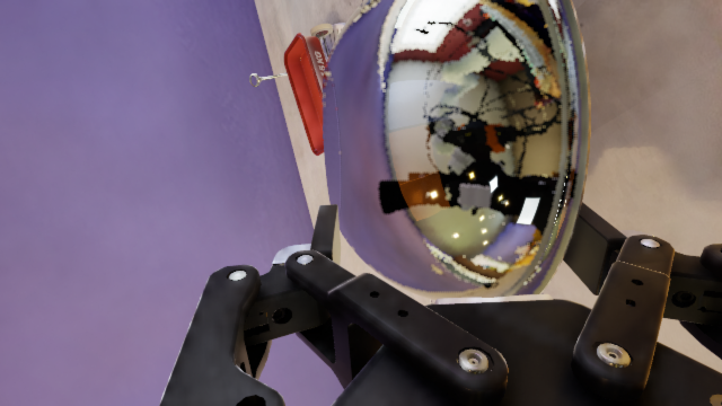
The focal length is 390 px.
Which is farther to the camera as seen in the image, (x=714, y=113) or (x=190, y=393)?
(x=714, y=113)

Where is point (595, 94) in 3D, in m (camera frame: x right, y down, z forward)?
(0.117, -0.055, 0.197)

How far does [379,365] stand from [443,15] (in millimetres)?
123

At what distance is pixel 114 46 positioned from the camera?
447 mm

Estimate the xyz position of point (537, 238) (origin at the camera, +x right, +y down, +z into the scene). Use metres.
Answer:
(0.067, 0.013, 0.148)

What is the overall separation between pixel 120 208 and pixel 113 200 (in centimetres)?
1.1

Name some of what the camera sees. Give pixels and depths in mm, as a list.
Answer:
- red toy wagon (304, 50): 361 mm

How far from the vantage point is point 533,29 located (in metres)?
0.136

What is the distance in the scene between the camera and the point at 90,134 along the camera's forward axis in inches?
16.97

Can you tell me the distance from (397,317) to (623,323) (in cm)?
4.5

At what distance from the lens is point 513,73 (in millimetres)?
133

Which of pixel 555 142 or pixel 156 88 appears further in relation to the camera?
pixel 156 88

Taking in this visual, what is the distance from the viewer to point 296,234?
0.547 meters

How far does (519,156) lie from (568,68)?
3.4 cm

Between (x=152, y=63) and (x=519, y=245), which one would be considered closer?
(x=519, y=245)

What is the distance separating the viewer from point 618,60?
0.605 feet

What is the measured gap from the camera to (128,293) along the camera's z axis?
1.448 feet

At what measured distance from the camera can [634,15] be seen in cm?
17.5
